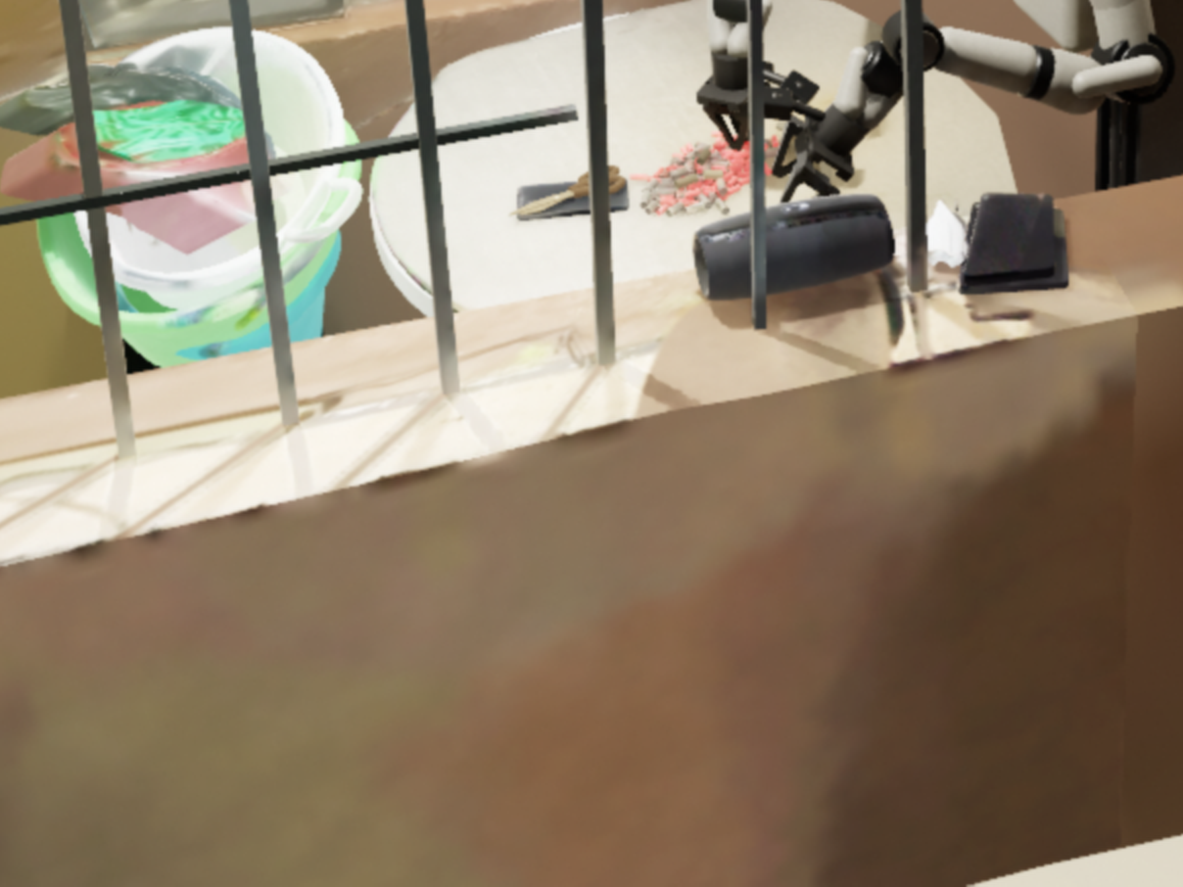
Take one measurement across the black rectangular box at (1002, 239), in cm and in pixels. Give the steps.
Real span ≈ 9.5 cm
Endpoints: (970, 239), (1054, 239)
Apparent span = 1054 − 970 = 84 px
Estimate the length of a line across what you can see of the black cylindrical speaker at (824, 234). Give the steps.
Real span ≈ 9.5 cm
Endpoints: (817, 198), (833, 281)
Apparent span = √((833 − 817)² + (281 − 198)²) = 85 px
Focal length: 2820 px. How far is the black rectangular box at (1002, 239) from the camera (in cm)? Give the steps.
Depth = focal length × real span ÷ apparent span = 2820 × 9.5 ÷ 84 = 318.9 cm
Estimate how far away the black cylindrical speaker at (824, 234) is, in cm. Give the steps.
Depth = focal length × real span ÷ apparent span = 2820 × 9.5 ÷ 85 = 315.2 cm
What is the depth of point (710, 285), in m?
3.138
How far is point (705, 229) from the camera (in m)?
3.150
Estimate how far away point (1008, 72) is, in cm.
334.2
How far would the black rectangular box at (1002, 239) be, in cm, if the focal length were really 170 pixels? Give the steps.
Depth = focal length × real span ÷ apparent span = 170 × 9.5 ÷ 84 = 19.2 cm
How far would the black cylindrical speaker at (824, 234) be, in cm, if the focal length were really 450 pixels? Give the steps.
Depth = focal length × real span ÷ apparent span = 450 × 9.5 ÷ 85 = 50.3 cm
